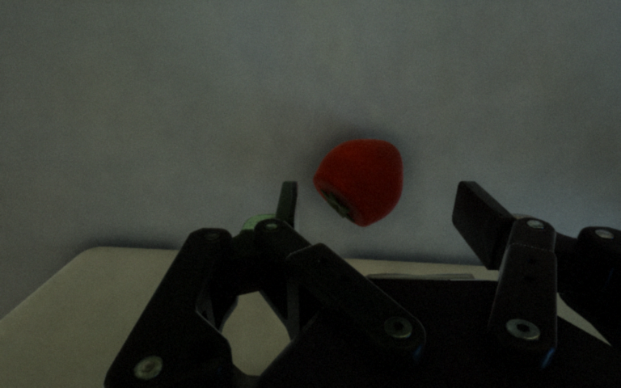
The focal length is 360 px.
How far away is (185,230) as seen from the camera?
229 millimetres

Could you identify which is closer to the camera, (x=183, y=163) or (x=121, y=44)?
(x=121, y=44)

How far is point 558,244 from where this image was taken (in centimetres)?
11.8

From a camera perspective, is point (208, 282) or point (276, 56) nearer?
point (208, 282)

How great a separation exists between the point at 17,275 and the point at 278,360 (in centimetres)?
25.1

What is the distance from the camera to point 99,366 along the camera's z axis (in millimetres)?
146

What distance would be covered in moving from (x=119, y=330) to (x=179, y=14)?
0.496 feet

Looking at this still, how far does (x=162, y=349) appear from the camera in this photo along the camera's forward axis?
74 mm

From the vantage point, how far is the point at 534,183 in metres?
0.218

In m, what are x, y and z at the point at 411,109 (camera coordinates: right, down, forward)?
(0.055, -0.046, 0.197)

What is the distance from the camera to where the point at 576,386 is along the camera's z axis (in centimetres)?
6.9

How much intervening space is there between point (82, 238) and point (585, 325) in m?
0.298

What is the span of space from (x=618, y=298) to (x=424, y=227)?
12.0cm

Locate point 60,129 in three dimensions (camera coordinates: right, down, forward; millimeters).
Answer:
(-138, -35, 199)

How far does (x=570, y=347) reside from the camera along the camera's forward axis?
0.077 meters

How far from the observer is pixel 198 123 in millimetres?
199

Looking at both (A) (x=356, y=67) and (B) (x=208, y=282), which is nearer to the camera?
(B) (x=208, y=282)
